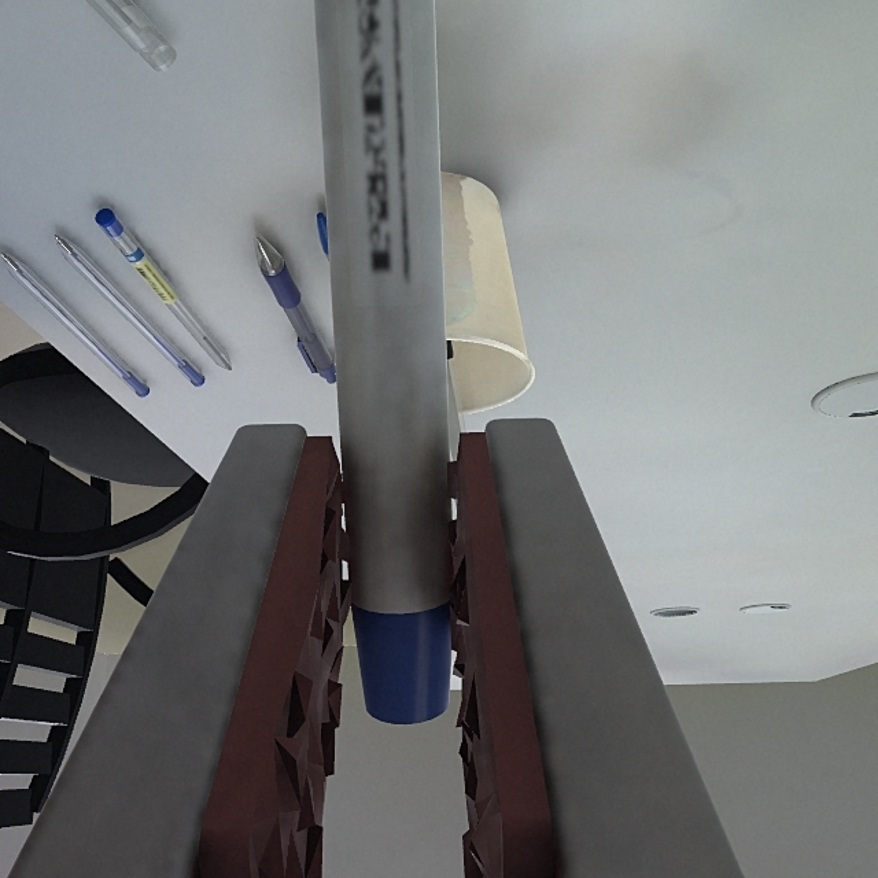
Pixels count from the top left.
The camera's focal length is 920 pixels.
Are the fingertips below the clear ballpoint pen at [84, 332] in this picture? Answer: Yes.
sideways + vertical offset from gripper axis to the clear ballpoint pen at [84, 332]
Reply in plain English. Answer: The gripper should go 154 millimetres to the left and 94 millimetres down.
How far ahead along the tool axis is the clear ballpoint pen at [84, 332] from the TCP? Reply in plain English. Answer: That'd be 349 millimetres.
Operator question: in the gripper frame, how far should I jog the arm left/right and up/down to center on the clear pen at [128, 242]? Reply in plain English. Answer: The sideways and vertical offset from the gripper's axis to the clear pen at [128, 242] is 111 millimetres to the left and 40 millimetres down.
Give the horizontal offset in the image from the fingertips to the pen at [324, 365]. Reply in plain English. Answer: Just about 46 millimetres to the left.
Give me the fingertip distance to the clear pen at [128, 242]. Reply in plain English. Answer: 317 millimetres.
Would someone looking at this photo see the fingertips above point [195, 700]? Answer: Yes.
